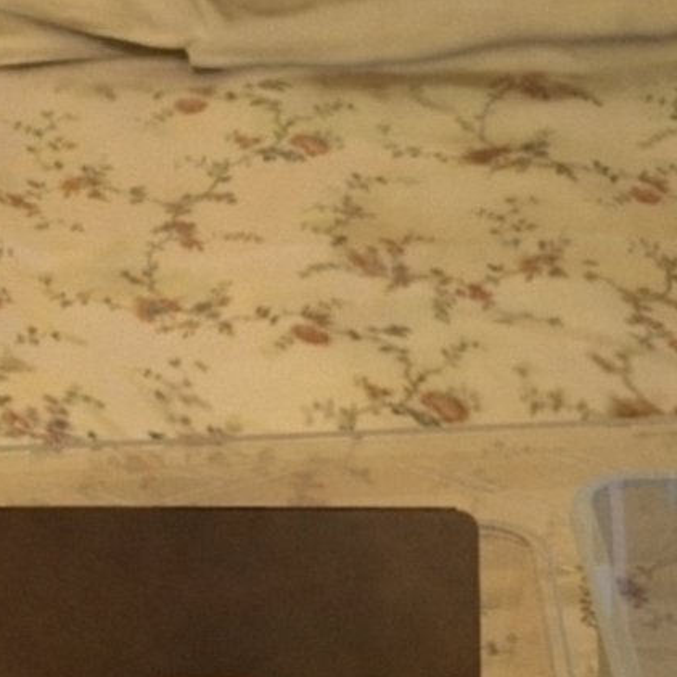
**Question:** Camera-to-surface at <121, 399> range? (Unit: meters) No need to be exact.
**Answer:** 3.2 m.

**Question:** how far apart the surface at <121, 399> and the surface at <317, 629>
(Unit: meters) No need to be exact.
**Answer:** 0.8 m.

**Question:** What's the distance from my viewpoint to the surface at <213, 375>? (Unit: meters) No need to be exact.
**Answer:** 3.2 m.

**Question:** What's the extra depth of the surface at <282, 304> beyond the surface at <317, 629>? (Unit: meters) No need to be exact.
**Answer:** 0.9 m.

**Question:** Depth estimate for the surface at <388, 179>, please. (Unit: meters) No need to be exact.
**Answer:** 3.5 m.

**Question:** Along the viewing direction, how far away is the surface at <470, 563>? (Unit: meters) No need to be exact.
**Answer:** 2.4 m.

